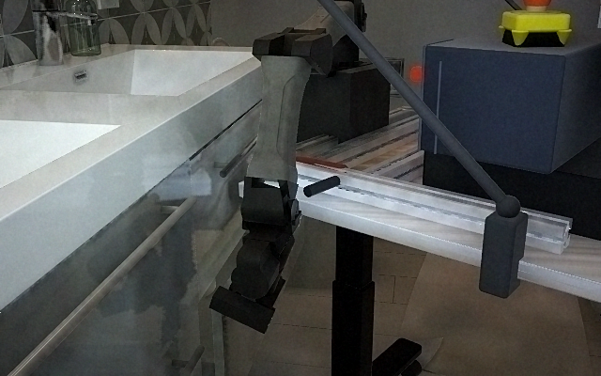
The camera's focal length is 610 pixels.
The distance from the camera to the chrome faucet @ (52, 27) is 1.246 m.
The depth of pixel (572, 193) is 0.827 m.
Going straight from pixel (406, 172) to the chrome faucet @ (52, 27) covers 0.776 m.
